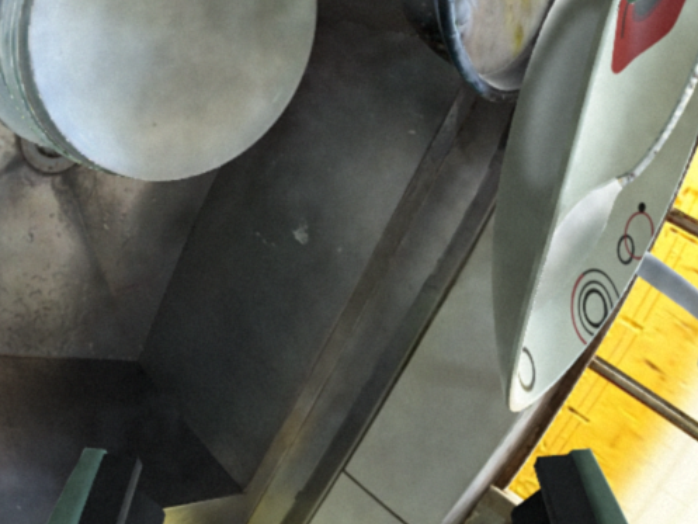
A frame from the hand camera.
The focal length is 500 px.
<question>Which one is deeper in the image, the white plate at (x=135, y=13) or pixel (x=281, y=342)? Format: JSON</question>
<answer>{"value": "pixel (x=281, y=342)"}</answer>
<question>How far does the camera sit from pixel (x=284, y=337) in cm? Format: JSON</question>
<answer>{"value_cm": 58.8}</answer>
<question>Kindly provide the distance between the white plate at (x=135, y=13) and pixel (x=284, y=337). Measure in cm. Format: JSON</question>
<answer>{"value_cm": 39.3}</answer>
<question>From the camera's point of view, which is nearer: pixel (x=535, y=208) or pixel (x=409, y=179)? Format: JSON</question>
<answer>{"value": "pixel (x=535, y=208)"}</answer>
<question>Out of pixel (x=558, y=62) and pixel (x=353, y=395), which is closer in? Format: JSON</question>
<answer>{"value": "pixel (x=558, y=62)"}</answer>
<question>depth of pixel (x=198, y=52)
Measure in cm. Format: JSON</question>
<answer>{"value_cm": 40.0}</answer>
